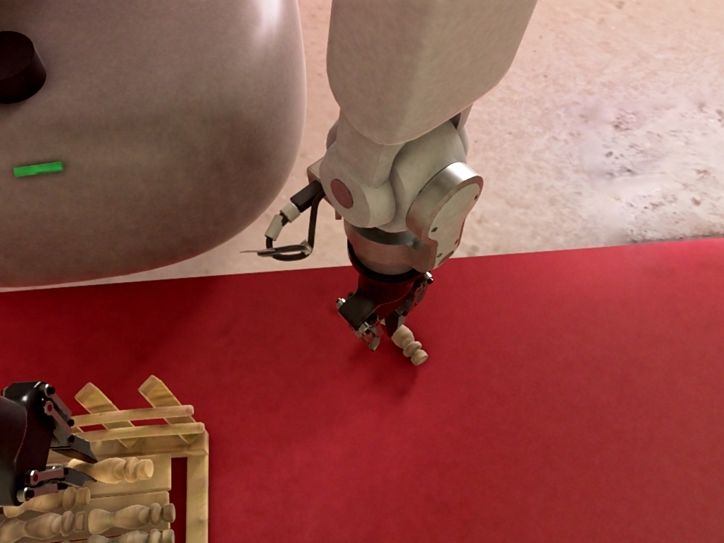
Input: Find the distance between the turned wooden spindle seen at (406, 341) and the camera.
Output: 0.812 m
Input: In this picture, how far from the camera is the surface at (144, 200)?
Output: 0.703 m
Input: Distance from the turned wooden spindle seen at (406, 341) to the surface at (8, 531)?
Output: 0.430 m
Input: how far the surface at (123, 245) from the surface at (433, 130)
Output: 0.413 m
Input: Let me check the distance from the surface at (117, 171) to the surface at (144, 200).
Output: 0.041 m
